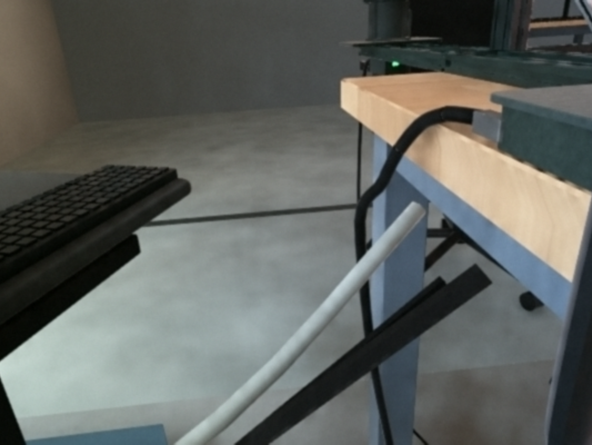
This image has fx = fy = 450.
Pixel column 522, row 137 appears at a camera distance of 176mm.
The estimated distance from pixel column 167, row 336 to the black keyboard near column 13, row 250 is 910mm.
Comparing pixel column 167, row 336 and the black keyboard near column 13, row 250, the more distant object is pixel column 167, row 336.
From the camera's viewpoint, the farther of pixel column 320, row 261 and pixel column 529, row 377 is pixel column 320, row 261.
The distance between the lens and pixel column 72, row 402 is 1092mm.
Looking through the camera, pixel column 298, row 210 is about 2171mm away.
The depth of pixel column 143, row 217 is 605mm.
